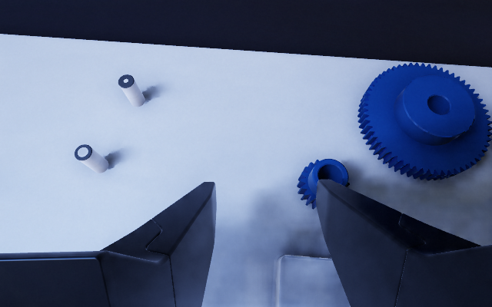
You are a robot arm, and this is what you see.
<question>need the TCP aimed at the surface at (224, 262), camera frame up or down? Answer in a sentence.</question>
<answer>Aiming the end effector at the surface at (224, 262) requires, in the camera image, a move down.</answer>
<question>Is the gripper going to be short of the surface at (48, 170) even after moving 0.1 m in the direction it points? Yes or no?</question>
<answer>no</answer>
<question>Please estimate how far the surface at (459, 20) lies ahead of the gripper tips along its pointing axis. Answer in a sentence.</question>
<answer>Along the tool axis, the surface at (459, 20) sits beyond the tool tip by 0.114 m.</answer>
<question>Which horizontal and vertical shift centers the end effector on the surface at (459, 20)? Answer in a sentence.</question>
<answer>Centering the claw on the surface at (459, 20) means moving it 0.130 m right and 0.060 m up.</answer>
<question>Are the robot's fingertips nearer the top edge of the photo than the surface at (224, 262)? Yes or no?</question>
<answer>Yes.</answer>
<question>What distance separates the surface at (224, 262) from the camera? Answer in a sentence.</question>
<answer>The depth of the surface at (224, 262) is 0.141 m.</answer>
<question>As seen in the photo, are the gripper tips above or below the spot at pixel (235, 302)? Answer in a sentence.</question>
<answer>In the photo, the gripper tips are above the spot at pixel (235, 302).</answer>
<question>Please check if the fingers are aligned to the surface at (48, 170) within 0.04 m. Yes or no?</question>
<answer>no</answer>
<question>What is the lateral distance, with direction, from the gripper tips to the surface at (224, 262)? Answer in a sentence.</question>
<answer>The horizontal offset in the image from the tool tip to the surface at (224, 262) is 0.016 m left.</answer>
